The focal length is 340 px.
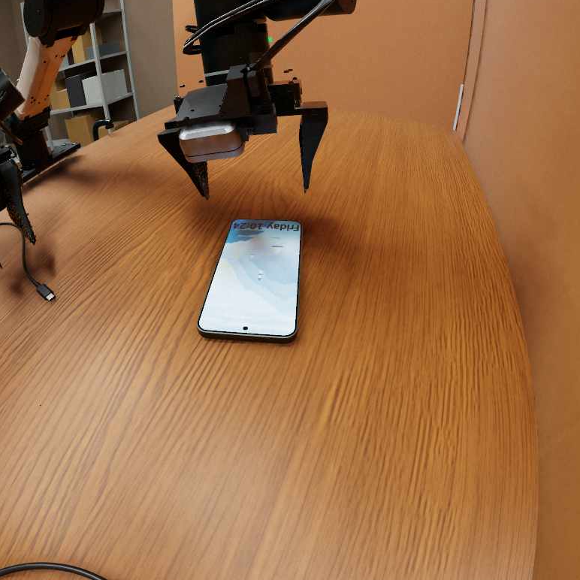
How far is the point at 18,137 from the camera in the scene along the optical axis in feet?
1.410

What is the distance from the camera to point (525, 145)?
305 millimetres

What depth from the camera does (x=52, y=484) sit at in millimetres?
152

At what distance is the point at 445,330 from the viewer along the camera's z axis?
25.5 cm

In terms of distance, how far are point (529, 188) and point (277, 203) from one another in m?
0.293

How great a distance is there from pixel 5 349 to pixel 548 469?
432 mm

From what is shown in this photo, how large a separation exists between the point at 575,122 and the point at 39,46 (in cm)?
59.2

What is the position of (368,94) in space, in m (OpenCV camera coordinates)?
(0.203, -0.495, 0.750)

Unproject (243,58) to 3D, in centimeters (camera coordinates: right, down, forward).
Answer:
(-3.3, -17.6, 21.5)

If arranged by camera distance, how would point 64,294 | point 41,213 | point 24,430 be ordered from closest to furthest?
point 24,430 < point 64,294 < point 41,213

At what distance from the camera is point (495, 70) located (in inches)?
16.67

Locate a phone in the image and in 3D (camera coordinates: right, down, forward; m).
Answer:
(243,304), at (-0.036, 0.011, 0.262)

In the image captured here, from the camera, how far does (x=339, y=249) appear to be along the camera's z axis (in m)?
0.332

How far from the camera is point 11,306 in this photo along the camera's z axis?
26.5cm

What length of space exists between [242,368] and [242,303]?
0.183 feet

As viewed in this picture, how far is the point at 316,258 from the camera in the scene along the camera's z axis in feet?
1.049

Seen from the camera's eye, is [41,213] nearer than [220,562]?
No

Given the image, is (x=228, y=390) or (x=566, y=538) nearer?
(x=566, y=538)
